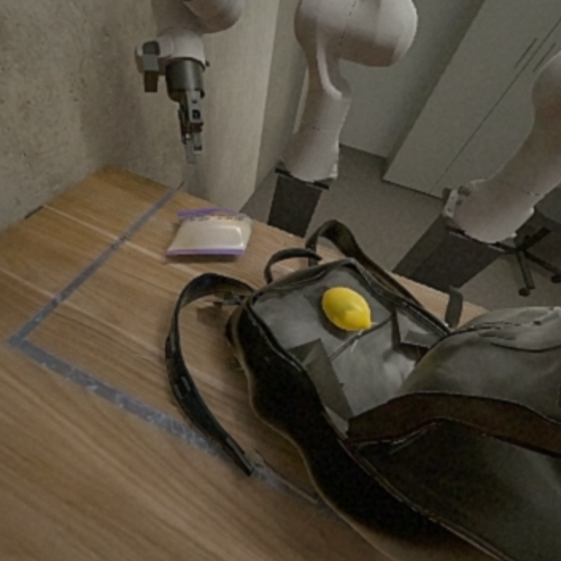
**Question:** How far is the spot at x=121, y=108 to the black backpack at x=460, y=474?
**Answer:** 95.1 centimetres

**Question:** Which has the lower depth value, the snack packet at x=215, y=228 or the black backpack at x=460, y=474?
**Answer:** the black backpack

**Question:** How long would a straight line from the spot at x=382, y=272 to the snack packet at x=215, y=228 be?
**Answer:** 36.4 centimetres

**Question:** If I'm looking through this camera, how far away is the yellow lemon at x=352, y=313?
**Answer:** 41.5 centimetres

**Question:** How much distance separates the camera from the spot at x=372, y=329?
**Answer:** 47.8 centimetres

